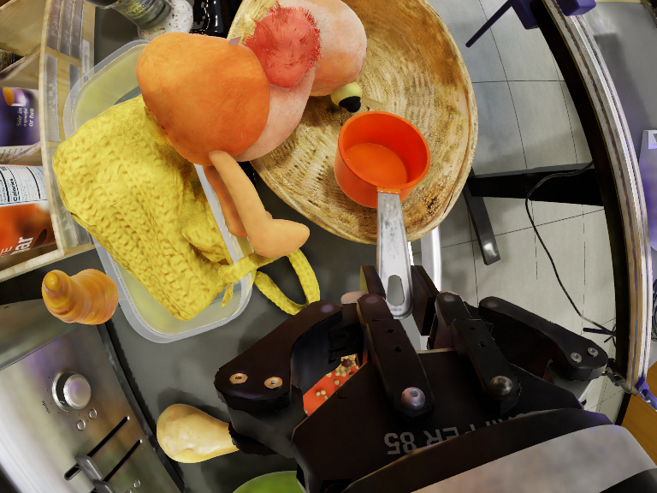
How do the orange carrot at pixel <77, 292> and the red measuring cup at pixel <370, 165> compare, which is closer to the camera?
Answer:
The orange carrot
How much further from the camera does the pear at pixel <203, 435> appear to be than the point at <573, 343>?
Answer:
178 mm
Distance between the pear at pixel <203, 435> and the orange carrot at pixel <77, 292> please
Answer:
222 mm
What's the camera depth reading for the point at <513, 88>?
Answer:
1027 mm
